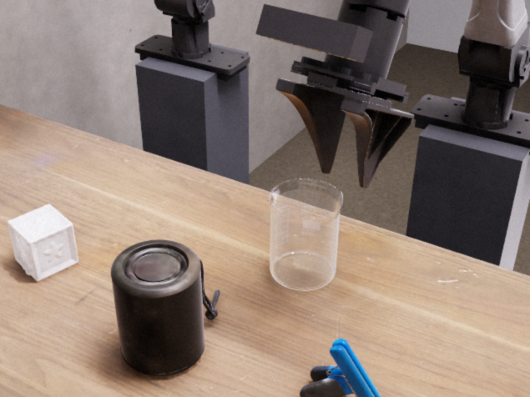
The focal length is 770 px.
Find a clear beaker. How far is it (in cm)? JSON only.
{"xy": [306, 258], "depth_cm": 77.2}
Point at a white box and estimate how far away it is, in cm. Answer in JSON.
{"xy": [46, 255], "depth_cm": 82.0}
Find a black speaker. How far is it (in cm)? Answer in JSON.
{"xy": [148, 270], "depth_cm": 67.7}
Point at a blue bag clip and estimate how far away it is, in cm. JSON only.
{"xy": [360, 383], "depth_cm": 64.0}
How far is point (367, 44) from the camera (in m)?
0.596
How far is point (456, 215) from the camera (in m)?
1.099
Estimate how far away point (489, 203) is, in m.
1.061
